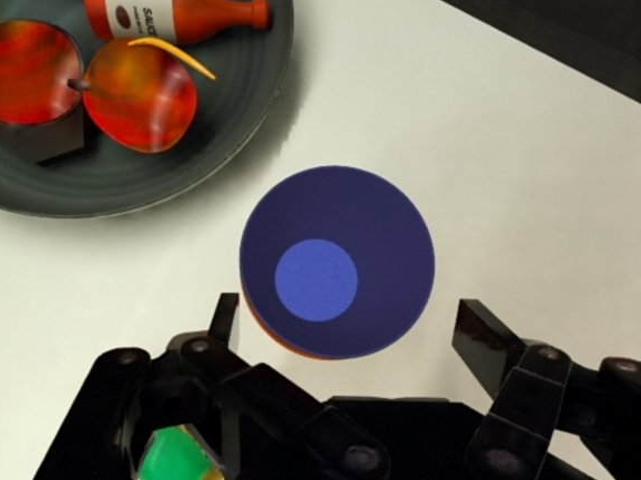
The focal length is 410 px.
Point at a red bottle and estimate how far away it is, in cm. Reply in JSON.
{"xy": [148, 11], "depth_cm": 24.6}
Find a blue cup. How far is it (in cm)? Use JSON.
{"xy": [344, 252], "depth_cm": 24.3}
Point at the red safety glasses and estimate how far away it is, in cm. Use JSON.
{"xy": [143, 113], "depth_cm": 23.5}
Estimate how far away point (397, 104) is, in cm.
28.2
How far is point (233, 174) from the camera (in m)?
0.270
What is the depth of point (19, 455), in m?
0.237
